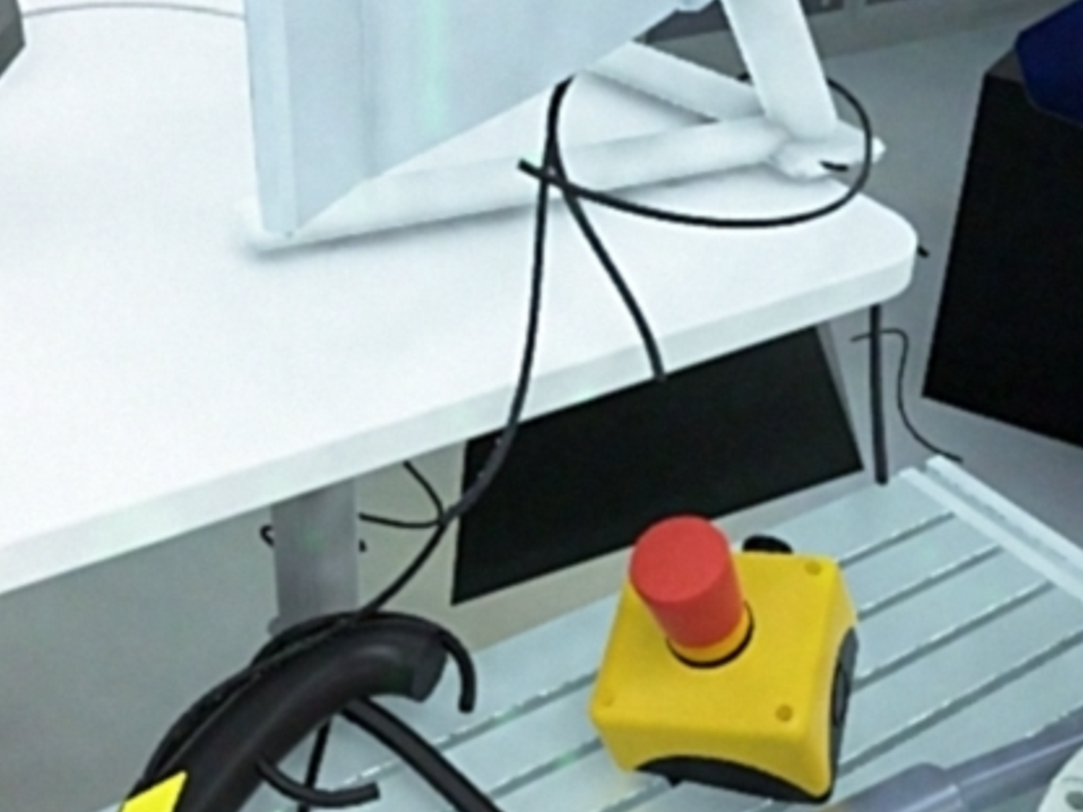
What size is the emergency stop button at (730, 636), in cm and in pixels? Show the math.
Real span ≈ 9.7 cm
Opposite edges: (704, 785), (748, 536)
Apparent span = √((748 − 704)² + (785 − 536)²) = 253 px
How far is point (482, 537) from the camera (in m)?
0.693
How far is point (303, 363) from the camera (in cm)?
56.9
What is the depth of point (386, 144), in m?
0.467
